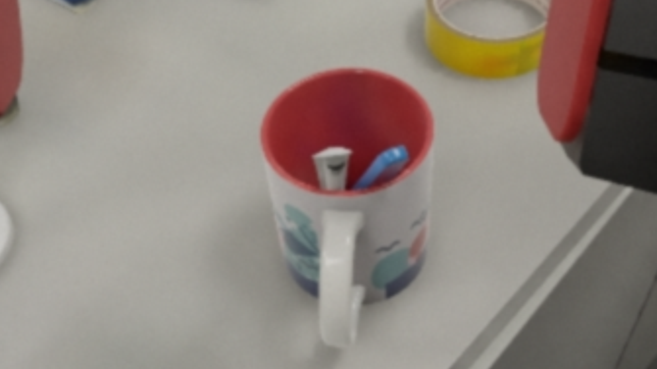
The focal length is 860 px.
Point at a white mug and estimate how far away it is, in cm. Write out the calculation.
Position in the image: (373, 265)
Edges: (335, 69), (379, 301)
Size in the image = sqrt((379 - 335)^2 + (301 - 69)^2) = 236 px
Real size: about 12.0 cm
Distance = focal length * real size / size in the image = 860 * 12.0 / 236 = 43.7 cm
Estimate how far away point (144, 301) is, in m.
0.469
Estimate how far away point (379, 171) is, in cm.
36.5
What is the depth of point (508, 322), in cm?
47.5
